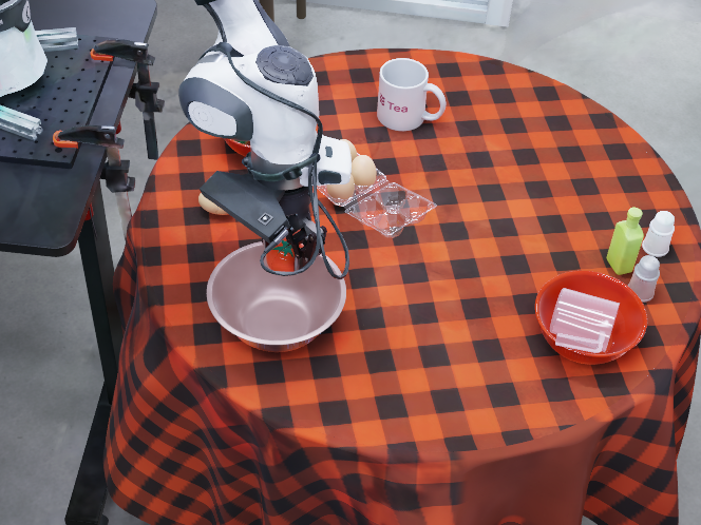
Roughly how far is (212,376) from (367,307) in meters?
0.263

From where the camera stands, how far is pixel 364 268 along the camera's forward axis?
74.43 inches

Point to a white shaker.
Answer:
(661,228)

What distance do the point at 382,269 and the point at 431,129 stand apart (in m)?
0.344

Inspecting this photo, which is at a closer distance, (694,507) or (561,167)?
(561,167)

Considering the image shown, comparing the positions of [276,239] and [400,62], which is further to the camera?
[400,62]

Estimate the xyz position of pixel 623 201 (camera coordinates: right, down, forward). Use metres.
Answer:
(0.452, -0.101, 2.013)

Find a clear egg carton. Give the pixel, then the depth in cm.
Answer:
(394, 207), 192.3 cm

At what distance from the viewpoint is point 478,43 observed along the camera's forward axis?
3484 millimetres

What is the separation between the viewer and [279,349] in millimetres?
1727

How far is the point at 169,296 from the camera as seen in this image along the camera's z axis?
1836 mm

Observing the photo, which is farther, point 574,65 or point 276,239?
point 574,65

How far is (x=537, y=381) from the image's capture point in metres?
1.756

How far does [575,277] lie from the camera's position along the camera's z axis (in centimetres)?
182.7

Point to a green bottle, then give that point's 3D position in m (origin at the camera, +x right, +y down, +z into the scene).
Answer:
(627, 229), at (0.420, -0.050, 1.843)

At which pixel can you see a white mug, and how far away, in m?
(400, 112), 2.076 m

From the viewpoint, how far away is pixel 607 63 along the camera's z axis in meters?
3.445

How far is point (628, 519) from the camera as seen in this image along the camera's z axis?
1920 millimetres

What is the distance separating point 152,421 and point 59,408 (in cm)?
72.6

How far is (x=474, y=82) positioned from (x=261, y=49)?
72.3 centimetres

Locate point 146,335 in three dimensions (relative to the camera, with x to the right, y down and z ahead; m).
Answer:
(-0.310, 0.111, 1.845)
